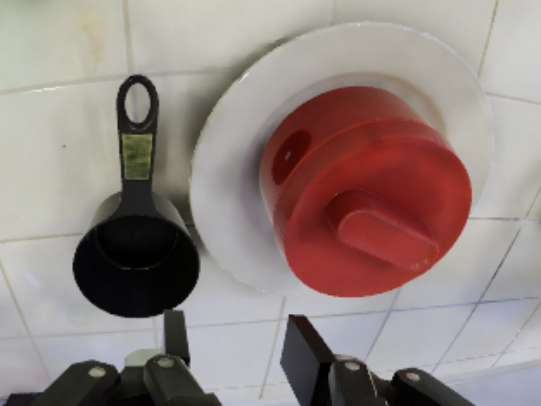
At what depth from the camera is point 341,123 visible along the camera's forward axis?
0.239 metres

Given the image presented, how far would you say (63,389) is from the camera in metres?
0.094

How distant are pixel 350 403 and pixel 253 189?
20.7cm

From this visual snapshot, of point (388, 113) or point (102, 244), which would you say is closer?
point (388, 113)

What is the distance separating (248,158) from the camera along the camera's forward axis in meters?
0.280

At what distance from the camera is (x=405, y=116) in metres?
0.243

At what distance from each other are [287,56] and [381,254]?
11.7 cm

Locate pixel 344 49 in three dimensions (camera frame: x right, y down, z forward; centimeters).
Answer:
(4.2, -8.4, 24.1)

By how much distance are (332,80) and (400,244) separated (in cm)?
9.9

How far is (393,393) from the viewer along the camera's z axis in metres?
0.125

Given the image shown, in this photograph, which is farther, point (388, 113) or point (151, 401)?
point (388, 113)

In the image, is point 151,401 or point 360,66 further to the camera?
point 360,66

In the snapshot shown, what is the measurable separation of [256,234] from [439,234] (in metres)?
0.121

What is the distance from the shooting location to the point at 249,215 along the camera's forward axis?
305 mm

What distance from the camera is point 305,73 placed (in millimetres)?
248

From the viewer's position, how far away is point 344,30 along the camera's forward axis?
231 mm

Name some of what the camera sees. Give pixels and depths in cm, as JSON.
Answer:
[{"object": "black measuring cup", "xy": [159, 260], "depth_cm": 32.7}, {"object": "red lidded container", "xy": [381, 187], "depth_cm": 24.5}]

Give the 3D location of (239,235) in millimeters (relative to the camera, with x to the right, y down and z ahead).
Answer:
(-21, 22, 307)
